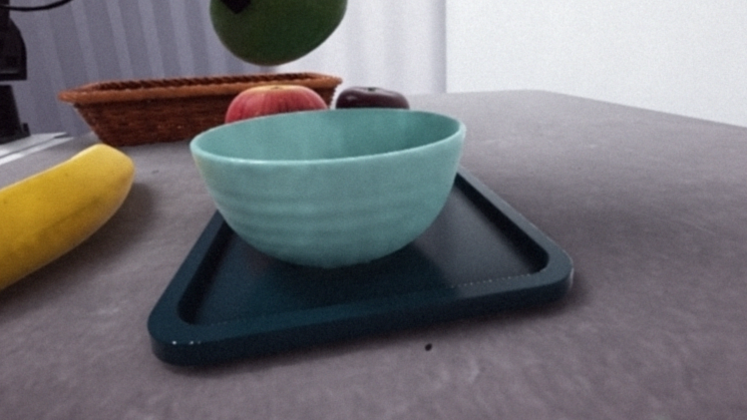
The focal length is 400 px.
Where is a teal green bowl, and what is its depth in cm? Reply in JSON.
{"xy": [351, 168], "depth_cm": 13.3}
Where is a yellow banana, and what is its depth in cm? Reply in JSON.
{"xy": [56, 210], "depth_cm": 18.5}
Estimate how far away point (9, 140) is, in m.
0.48
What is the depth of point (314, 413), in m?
0.11
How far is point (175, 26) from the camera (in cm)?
141.9
